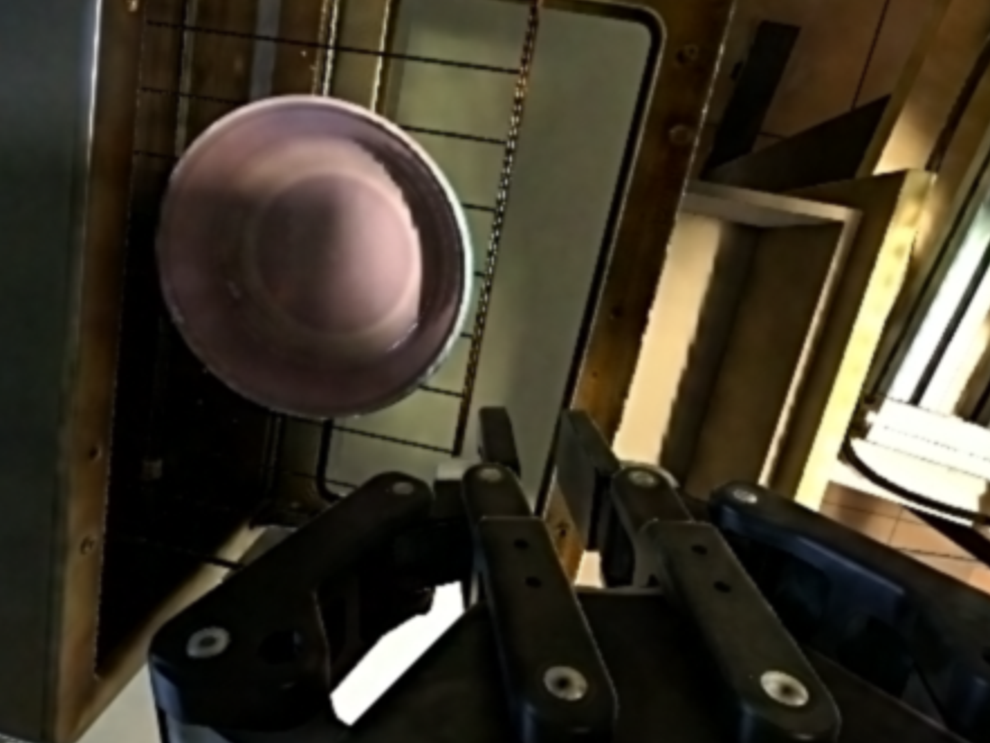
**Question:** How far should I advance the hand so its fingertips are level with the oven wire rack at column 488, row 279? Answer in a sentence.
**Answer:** The forward distance from the fingertips along the gripper's pointing direction to the oven wire rack at column 488, row 279 is 9.7cm.

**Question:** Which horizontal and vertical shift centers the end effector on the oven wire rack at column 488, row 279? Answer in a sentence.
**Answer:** Aiming the tool tip at the oven wire rack at column 488, row 279 without moving forward requires 0.3cm left and 2.8cm up.

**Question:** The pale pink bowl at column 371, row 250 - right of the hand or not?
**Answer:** no

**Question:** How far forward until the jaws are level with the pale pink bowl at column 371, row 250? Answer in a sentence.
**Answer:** Along where the gripper points, the separation between its tips and the pale pink bowl at column 371, row 250 is 9.5cm.

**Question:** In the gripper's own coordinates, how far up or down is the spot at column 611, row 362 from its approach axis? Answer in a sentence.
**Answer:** In the tool frame, the vertical correction needed to align with the spot at column 611, row 362 is 3.0cm down.

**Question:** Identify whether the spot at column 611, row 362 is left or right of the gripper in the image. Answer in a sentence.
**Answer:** For alignment with the spot at column 611, row 362, the direction of travel is right.

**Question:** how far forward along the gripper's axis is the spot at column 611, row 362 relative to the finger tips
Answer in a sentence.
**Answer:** The approach depth from the fingertips to the spot at column 611, row 362 is about 16.0cm.

